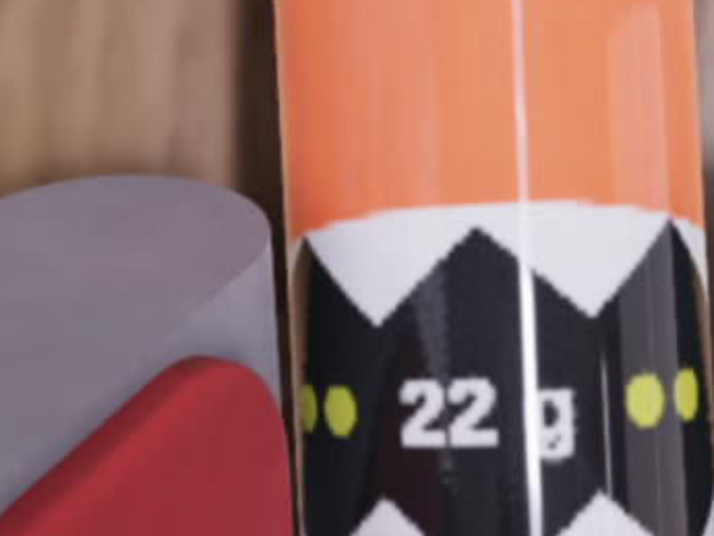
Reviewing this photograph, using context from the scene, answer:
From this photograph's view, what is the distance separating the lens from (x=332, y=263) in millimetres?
90

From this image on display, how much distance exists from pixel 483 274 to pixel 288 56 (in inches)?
0.76

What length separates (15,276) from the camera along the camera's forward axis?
0.270 feet

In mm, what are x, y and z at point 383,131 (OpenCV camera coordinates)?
(2, -8, 87)

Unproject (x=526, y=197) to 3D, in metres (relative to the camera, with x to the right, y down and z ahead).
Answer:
(0.009, -0.004, 0.085)

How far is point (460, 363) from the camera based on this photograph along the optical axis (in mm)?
86

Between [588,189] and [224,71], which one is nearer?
[588,189]

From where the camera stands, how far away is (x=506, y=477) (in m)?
0.09

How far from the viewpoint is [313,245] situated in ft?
0.30

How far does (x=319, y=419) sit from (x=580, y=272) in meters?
0.02

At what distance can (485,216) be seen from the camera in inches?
3.36

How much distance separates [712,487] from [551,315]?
0.055ft

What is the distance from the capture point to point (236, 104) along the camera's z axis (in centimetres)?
12.6

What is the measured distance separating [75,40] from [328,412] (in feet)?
0.16

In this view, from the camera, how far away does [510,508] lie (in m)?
0.09

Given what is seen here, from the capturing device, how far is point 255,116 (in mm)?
126

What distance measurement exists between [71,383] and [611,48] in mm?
36

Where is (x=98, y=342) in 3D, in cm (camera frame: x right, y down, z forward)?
(-1.3, 0.4, 7.5)

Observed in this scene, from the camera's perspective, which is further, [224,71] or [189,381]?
[224,71]
